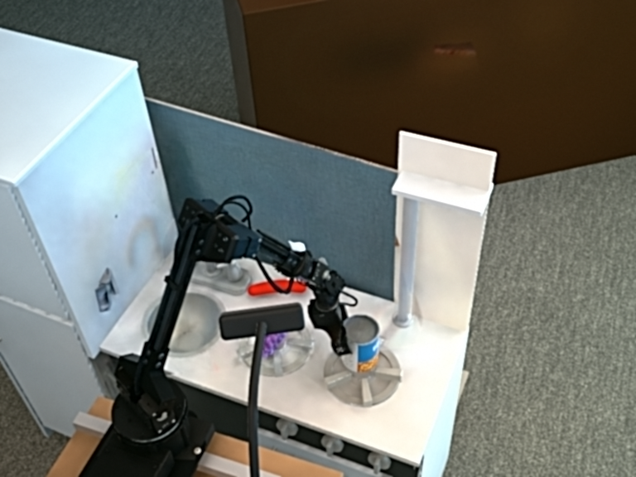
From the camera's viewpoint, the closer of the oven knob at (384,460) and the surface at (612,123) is the oven knob at (384,460).
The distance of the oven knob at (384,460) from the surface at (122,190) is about 0.64 metres.
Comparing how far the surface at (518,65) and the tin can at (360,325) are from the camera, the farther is the surface at (518,65).
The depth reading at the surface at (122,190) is 1.36 metres.
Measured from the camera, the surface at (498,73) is 2.08 metres away.
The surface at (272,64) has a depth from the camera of 1.88 metres.
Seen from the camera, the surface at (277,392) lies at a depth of 1.35 metres.
